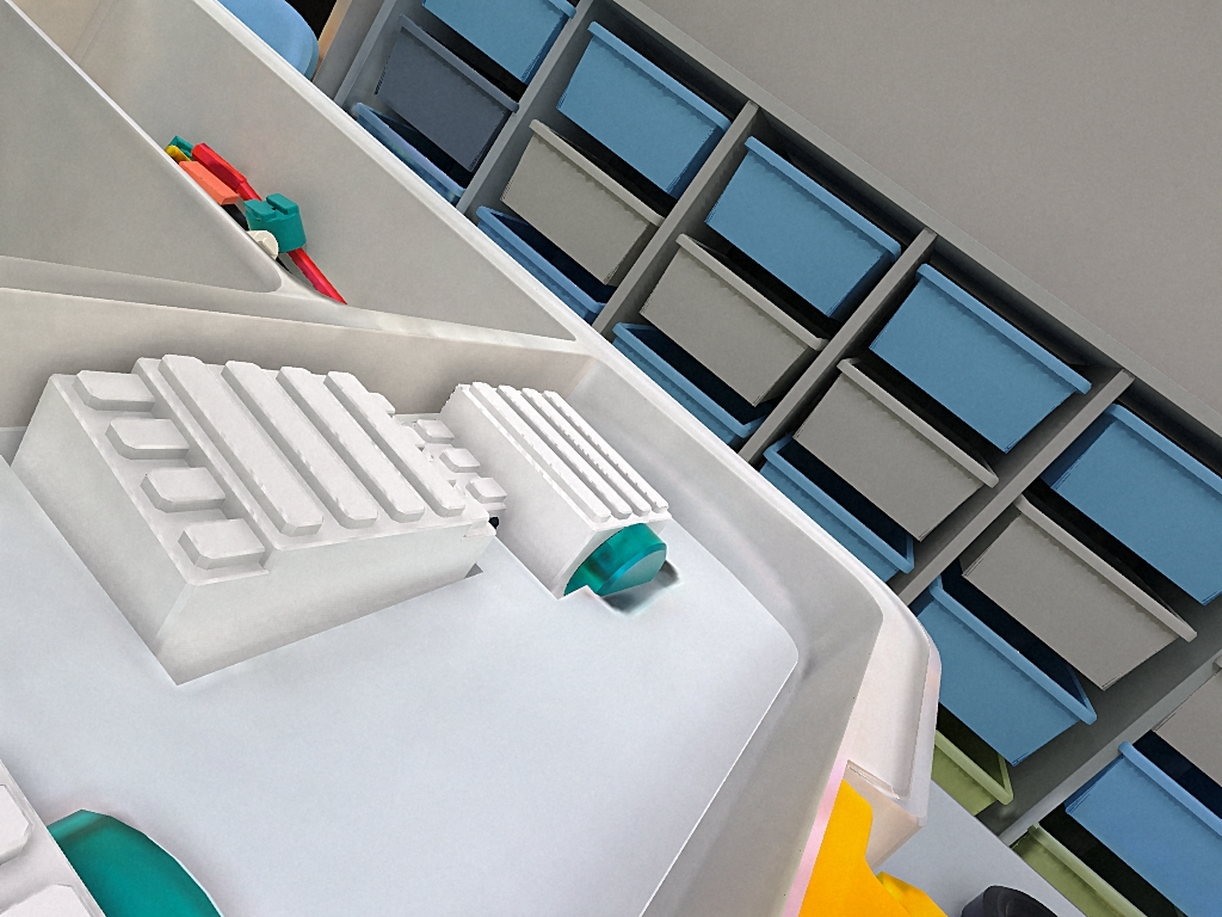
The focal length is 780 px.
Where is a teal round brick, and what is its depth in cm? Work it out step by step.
Location: (266, 217)
Edge pixels: (268, 196), (282, 253)
Span in pixels = √((282 − 268)² + (253 − 196)²) = 59 px
True span ≈ 1.7 cm
Depth = focal length × true span ÷ span in pixels = 780 × 1.7 ÷ 59 = 22.5 cm
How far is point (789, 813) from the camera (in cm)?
9.3
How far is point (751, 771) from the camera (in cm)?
12.7
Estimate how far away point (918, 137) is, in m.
1.541
